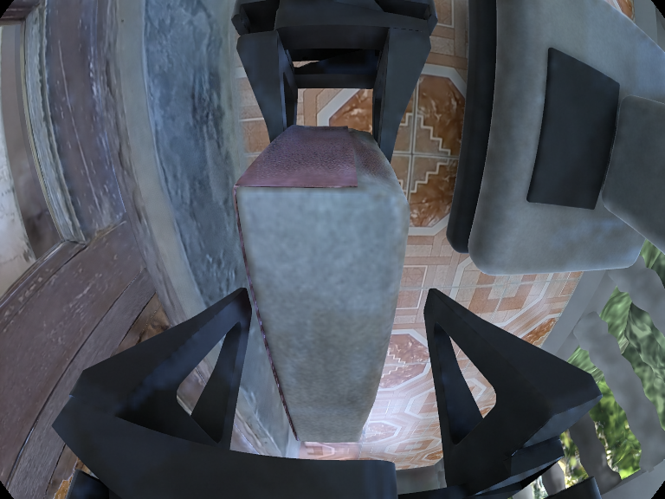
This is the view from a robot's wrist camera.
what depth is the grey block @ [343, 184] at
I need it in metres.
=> 0.065 metres
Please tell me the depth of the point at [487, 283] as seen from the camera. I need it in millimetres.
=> 606 millimetres
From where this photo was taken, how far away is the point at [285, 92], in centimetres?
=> 13.7 centimetres
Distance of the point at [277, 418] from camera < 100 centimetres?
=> yes
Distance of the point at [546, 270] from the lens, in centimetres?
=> 35.7 centimetres
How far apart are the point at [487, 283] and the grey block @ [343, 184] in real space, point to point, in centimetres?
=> 66.5 centimetres
